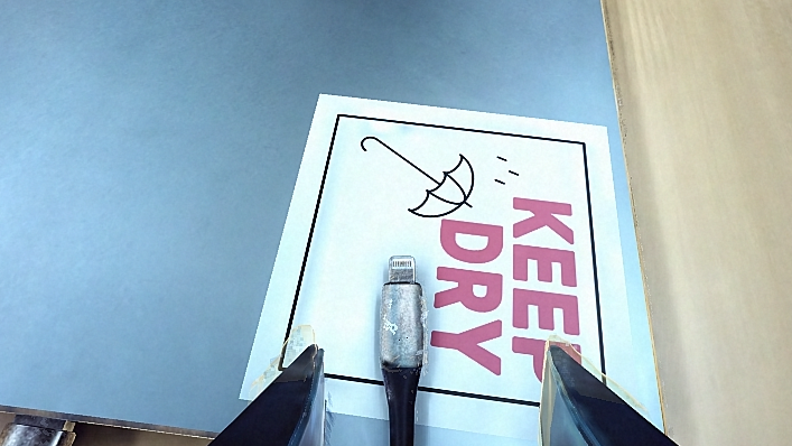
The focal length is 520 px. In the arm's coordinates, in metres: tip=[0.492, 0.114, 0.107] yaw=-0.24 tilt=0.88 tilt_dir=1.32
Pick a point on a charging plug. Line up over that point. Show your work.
Charging plug: pixel (401, 396)
Going straight down, the gripper lands at: (414, 420)
Gap right in the image ≈ -0.003 m
Gap up in the image ≈ 0.004 m
Image right, in the arm's axes = (cos(yaw), sin(yaw)) = (cos(-0.24), sin(-0.24)) = (0.971, -0.238)
Image up, in the arm's axes = (-sin(yaw), cos(yaw)) = (0.238, 0.971)
Move = gap right × image right + gap up × image up = -0.003 × (0.971, -0.238) + 0.004 × (0.238, 0.971) = (-0.002, 0.005) m
New position = tip + move = (0.492, 0.114) + (-0.002, 0.005) = (0.490, 0.119) m
Length of the move = √((-0.002)² + 0.005²) = 0.005 m
Lined up before moving (within 0.02 m)? 0.005 < 0.02, so yes
